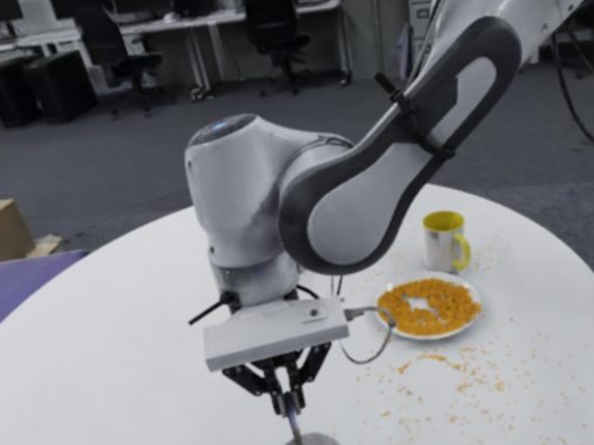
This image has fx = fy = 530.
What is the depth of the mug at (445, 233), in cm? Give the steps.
True size ≈ 12.5 cm
Opposite edges: (444, 210), (448, 271)
Size in pixels = sqrt((448 - 444)^2 + (271 - 210)^2) = 61 px
Distance from the camera = focal length * true size / size in pixels = 530 * 12.5 / 61 = 108.6 cm
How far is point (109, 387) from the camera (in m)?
0.90
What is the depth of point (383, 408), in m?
0.79
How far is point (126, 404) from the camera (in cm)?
85.8
